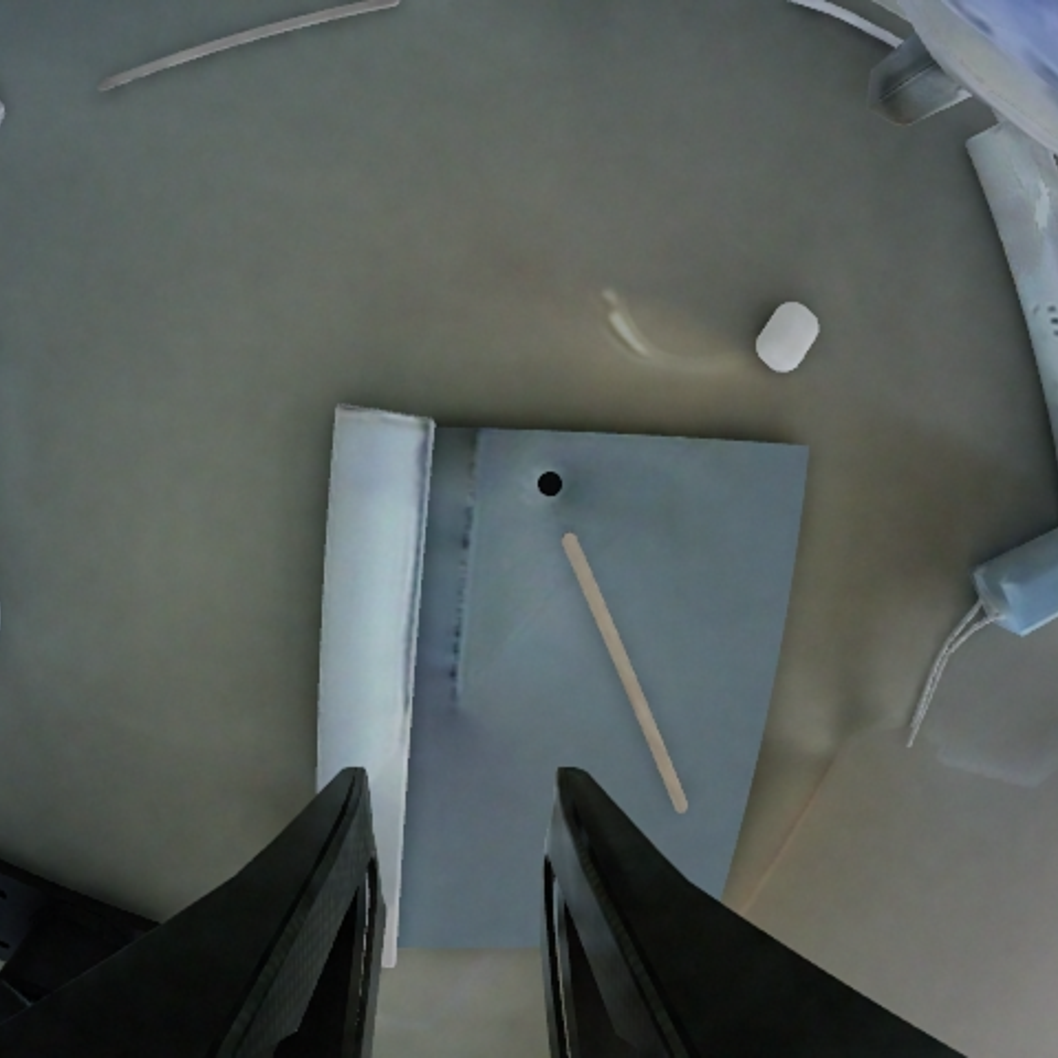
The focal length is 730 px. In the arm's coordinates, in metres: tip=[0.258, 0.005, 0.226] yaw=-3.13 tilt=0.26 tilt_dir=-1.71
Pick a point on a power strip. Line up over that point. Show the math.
Power strip: pixel (1012, 175)
Going straight down, the gripper lands at: (442, 564)
Offset right in the image ≈ 0.272 m
Offset up in the image ≈ 0.185 m
Image right, in the arm's axes = (cos(yaw), sin(yaw)) = (cos(-3.13), sin(-3.13)) = (-1.000, -0.012)
Image up, in the arm's axes = (-sin(yaw), cos(yaw)) = (0.012, -1.000)
Move = offset right × image right + offset up × image up = 0.272 × (-1.000, -0.012) + 0.185 × (0.012, -1.000) = (-0.270, -0.188) m
Target = tip + move = (0.258, 0.005) + (-0.270, -0.188) = (-0.012, -0.183) m
Distance to move = √((-0.270)² + (-0.188)²) = 0.329 m
Lined up already (within 0.02 m)? 0.329 ≥ 0.02, so no
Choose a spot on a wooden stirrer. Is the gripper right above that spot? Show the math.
Wooden stirrer: pixel (589, 583)
Going straight down, the gripper lands at: (442, 564)
Offset right in the image ≈ 0.058 m
Offset up in the image ≈ -0.009 m
Image right, in the arm's axes = (cos(yaw), sin(yaw)) = (cos(-3.13), sin(-3.13)) = (-1.000, -0.012)
Image up, in the arm's axes = (-sin(yaw), cos(yaw)) = (0.012, -1.000)
Move = offset right × image right + offset up × image up = 0.058 × (-1.000, -0.012) + (-0.009) × (0.012, -1.000) = (-0.058, 0.008) m
Target = tip + move = (0.258, 0.005) + (-0.058, 0.008) = (0.200, 0.013) m
Distance to move = √((-0.058)² + 0.008²) = 0.059 m
Lined up (within 0.02 m)? 0.059 ≥ 0.02, so no
